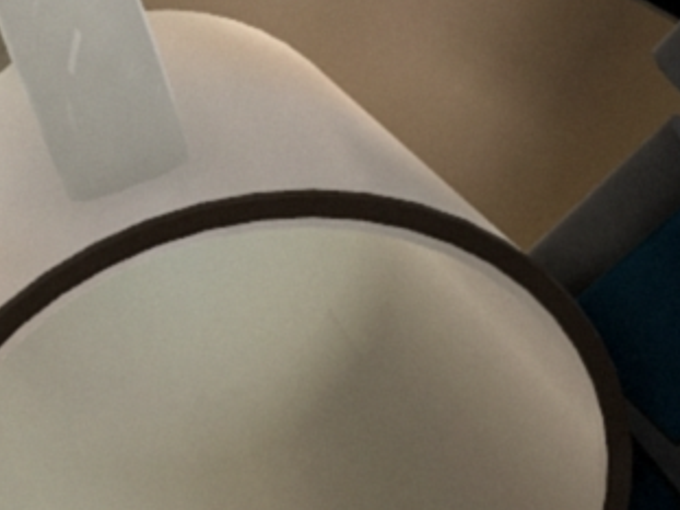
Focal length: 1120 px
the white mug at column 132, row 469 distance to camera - 7.4 inches
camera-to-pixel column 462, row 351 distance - 6.3 inches
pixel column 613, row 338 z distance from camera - 5.1 inches
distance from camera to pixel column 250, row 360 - 8.2 inches
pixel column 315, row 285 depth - 8.1 inches
